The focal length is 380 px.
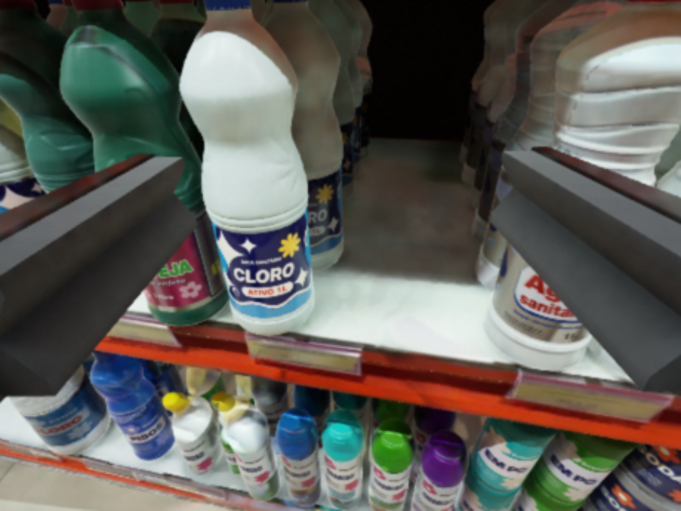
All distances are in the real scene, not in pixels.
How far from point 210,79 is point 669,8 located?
0.237m

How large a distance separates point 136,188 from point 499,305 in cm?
29.2

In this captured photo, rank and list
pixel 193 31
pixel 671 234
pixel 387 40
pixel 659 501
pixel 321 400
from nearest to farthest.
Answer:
pixel 671 234 < pixel 193 31 < pixel 659 501 < pixel 321 400 < pixel 387 40

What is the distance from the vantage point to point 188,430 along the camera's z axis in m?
0.553

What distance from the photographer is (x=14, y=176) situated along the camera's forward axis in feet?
1.163

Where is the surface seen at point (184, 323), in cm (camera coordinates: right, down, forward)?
(-14.0, 6.1, 34.0)

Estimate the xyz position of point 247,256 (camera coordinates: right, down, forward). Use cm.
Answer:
(-6.9, 0.1, 28.4)

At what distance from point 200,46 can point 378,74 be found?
55.3 cm

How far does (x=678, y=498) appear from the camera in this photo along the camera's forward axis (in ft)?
1.207

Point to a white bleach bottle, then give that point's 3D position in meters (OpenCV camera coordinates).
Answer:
[258,101], at (-0.049, -0.090, 0.227)

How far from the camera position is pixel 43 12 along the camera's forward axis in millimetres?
774

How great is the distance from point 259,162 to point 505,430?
356 mm

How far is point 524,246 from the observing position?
0.283 ft

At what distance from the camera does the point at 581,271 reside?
0.070 m

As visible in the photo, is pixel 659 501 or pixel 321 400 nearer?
pixel 659 501

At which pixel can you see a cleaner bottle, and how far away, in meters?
[393, 504], 0.516 meters

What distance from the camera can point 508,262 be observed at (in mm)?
290

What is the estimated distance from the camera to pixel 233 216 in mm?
264

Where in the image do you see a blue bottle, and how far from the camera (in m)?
[138, 408], 0.574 m
